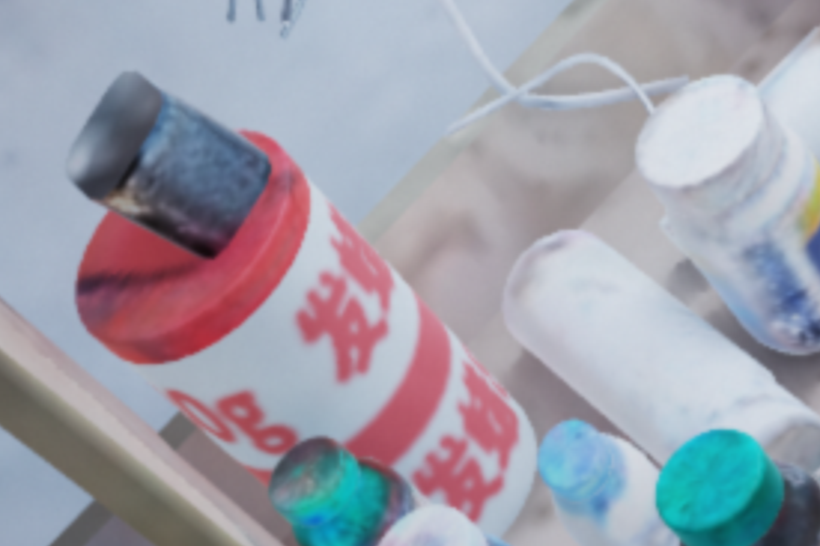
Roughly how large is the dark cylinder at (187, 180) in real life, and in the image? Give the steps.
True size ≈ 6.4 cm
Endpoints: (86, 119), (246, 215)
Apparent size = √((246 - 86)² + (215 - 119)²) = 187 px
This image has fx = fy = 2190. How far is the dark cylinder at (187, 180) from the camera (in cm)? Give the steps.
Depth = focal length × true size / apparent size = 2190 × 6.4 / 187 = 75.0 cm
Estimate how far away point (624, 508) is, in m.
0.74
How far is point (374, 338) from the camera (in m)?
0.80
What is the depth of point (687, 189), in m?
0.77
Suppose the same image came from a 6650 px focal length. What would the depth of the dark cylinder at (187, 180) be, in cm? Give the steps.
Depth = focal length × true size / apparent size = 6650 × 6.4 / 187 = 227.6 cm
